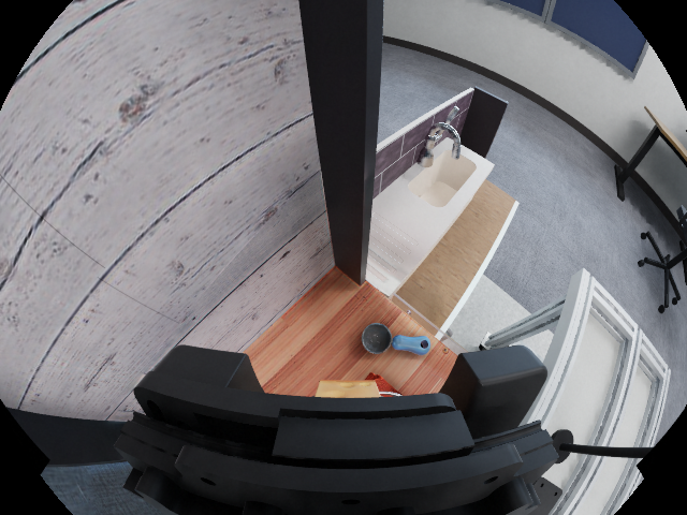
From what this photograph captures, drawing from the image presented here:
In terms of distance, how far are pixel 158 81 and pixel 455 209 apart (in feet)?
1.366

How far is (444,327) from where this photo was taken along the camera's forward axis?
1.378 ft

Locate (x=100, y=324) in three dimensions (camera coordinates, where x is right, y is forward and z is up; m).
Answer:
(-0.156, 0.109, -0.043)

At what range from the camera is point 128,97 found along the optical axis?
64mm

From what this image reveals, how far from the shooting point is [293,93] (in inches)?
5.12

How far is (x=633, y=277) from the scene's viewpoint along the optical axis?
33.73 inches

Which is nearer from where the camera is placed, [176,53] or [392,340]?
[176,53]

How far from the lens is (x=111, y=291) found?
10.8cm

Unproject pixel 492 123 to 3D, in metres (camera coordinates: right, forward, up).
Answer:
(0.343, 0.469, 0.308)

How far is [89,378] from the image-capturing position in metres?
0.112

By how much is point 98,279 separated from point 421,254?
35.8 centimetres

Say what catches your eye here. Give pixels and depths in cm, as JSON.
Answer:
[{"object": "scoop", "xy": [377, 337], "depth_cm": 30.1}]

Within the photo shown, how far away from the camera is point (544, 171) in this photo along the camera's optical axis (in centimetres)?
124.6

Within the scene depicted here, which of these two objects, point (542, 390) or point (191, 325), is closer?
point (191, 325)

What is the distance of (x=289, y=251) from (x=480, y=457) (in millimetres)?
231

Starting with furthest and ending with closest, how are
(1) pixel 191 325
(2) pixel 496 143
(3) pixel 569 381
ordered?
(2) pixel 496 143 → (3) pixel 569 381 → (1) pixel 191 325

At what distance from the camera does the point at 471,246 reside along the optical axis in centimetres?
49.7

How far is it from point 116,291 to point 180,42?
0.138 meters
